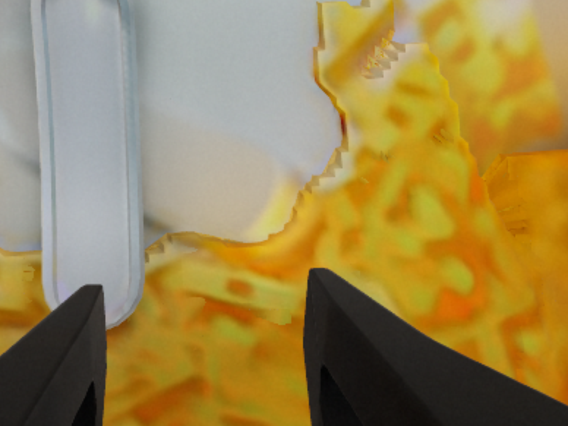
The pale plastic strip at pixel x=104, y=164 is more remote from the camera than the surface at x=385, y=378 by 8 cm.
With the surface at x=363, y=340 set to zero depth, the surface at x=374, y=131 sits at 8 cm.
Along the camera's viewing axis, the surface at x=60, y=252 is 16 cm out.
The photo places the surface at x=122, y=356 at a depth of 16 cm.
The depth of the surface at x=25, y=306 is 16 cm.
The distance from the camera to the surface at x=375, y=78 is 16 cm.
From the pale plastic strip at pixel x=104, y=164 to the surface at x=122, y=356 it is 4 cm.
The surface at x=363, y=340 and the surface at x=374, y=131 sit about 9 cm from each other.
